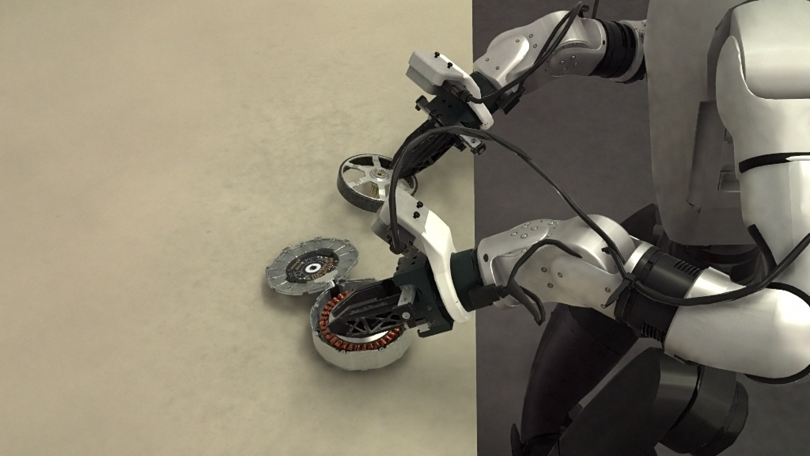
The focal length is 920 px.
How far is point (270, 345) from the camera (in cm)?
86.7
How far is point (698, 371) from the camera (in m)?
0.926
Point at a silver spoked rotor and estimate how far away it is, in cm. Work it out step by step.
Pixel: (379, 171)
Opposite edges: (338, 174), (385, 185)
Apparent size = sqrt((385 - 338)^2 + (185 - 174)^2) = 48 px
Actual size: about 5.1 cm
Distance from the camera = focal length * actual size / apparent size = 920 * 5.1 / 48 = 97.8 cm
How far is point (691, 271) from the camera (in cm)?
65.1
